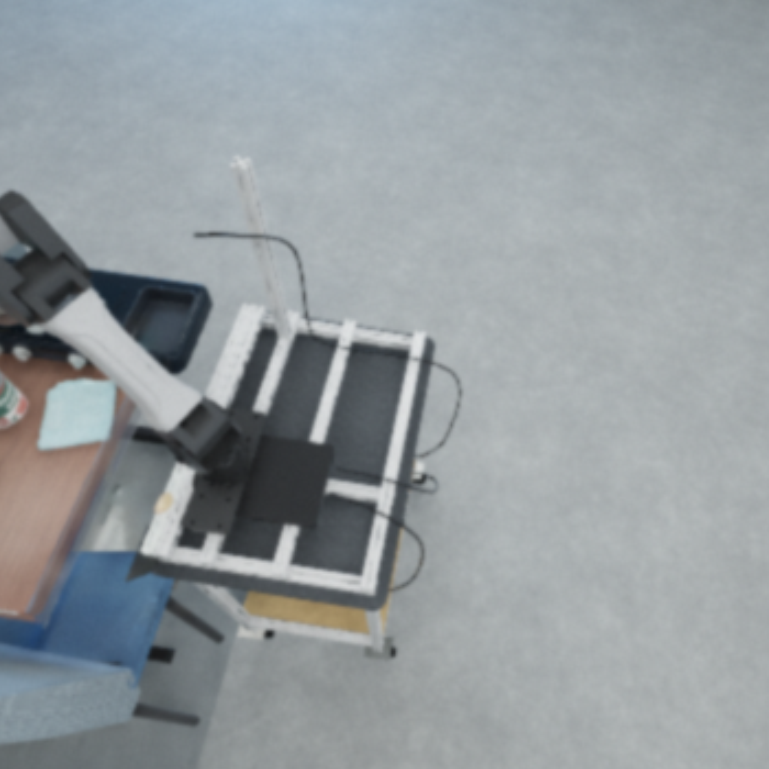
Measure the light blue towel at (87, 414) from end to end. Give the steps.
Physical size ≈ 10.7 cm
Endpoints: (44, 414), (114, 414)
Size in the image = 114 - 44 = 70 px
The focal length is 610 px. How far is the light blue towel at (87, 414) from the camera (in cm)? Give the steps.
Depth = focal length × physical size / size in the image = 610 × 10.7 / 70 = 93.2 cm
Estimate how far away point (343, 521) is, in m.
0.967
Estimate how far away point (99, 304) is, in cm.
74.0
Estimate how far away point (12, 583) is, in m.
0.848
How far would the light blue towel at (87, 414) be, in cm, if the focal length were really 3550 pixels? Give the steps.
Depth = focal length × physical size / size in the image = 3550 × 10.7 / 70 = 542.6 cm
